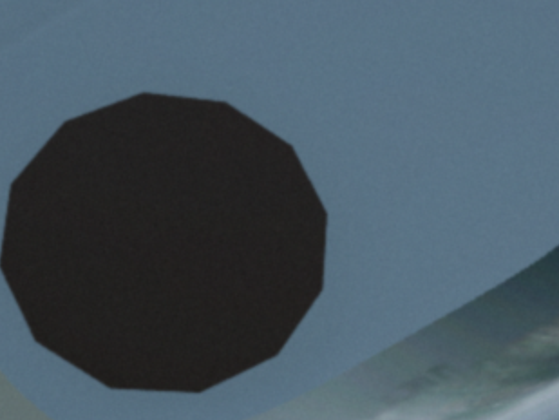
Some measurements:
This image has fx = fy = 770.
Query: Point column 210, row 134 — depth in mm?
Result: 161
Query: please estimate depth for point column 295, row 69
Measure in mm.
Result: 180
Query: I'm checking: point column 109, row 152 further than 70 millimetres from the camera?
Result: yes
